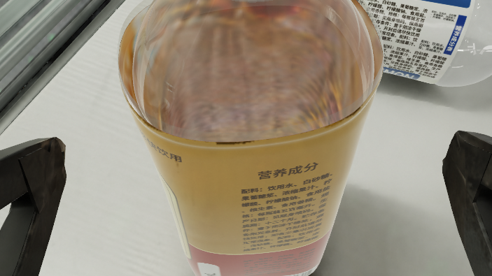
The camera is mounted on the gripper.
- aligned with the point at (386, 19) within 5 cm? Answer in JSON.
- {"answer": false}
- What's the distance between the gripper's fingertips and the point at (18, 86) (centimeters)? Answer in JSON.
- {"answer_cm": 24.9}
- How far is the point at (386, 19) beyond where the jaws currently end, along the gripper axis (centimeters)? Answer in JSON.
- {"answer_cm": 13.6}
